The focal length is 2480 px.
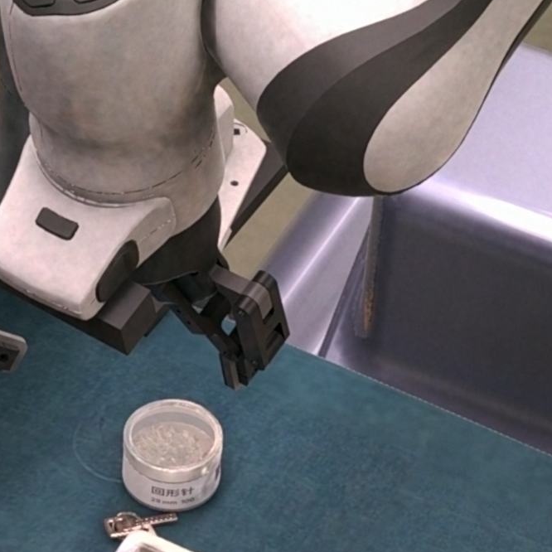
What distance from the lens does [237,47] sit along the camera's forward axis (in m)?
1.10

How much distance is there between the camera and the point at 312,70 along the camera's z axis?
1061mm

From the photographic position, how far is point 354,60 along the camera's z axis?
105.3 centimetres

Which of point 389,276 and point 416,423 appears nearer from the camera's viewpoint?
point 416,423

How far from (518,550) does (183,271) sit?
0.36 meters

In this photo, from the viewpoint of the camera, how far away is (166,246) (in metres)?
1.20

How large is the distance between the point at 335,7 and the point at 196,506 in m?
0.50

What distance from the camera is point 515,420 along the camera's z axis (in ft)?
5.80

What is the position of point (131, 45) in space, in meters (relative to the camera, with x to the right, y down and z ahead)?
(-0.062, -0.099, 1.066)

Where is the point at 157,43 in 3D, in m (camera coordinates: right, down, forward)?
(-0.052, -0.101, 1.075)

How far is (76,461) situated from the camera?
1519mm

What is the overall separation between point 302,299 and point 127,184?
0.99 metres

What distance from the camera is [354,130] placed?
41.76 inches

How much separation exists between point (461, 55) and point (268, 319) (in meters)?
0.24

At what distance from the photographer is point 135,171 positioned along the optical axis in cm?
113.9

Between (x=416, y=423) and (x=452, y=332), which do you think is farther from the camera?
(x=452, y=332)
